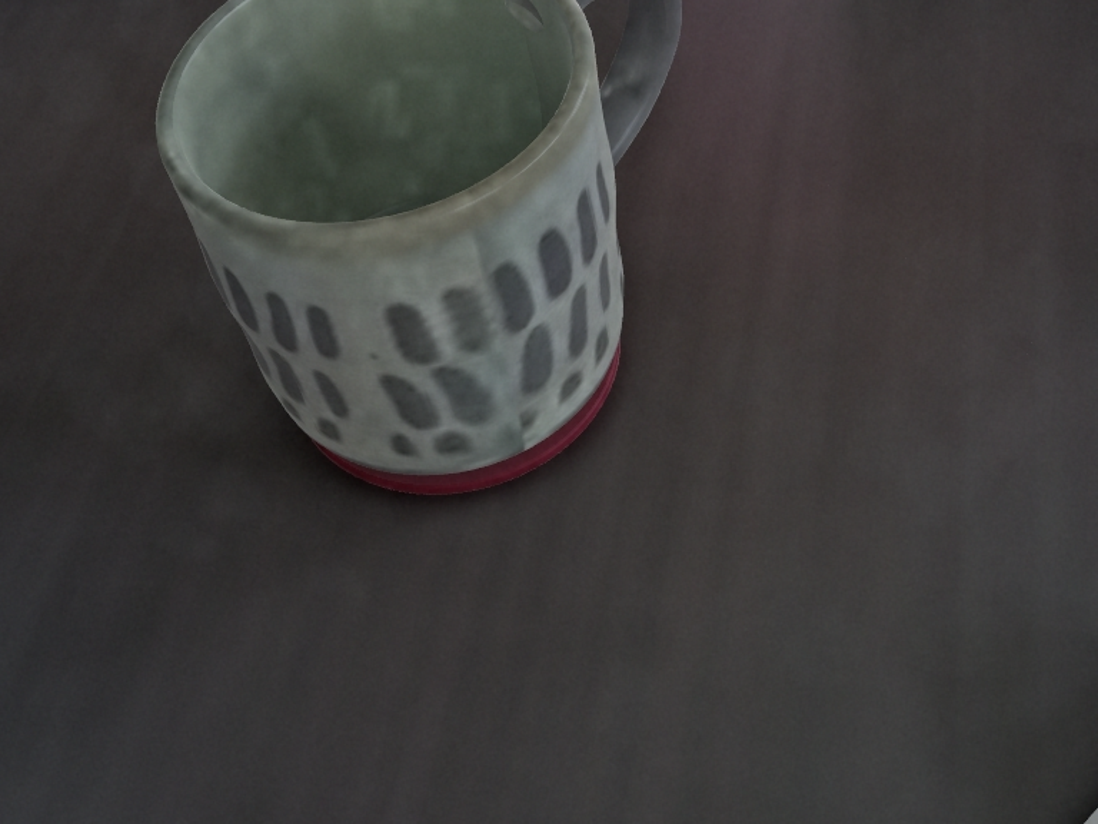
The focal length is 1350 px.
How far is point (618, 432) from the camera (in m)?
0.346
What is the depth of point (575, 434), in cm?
34.3
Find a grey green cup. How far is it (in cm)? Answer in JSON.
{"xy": [479, 189], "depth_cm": 26.7}
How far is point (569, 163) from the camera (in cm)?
28.2
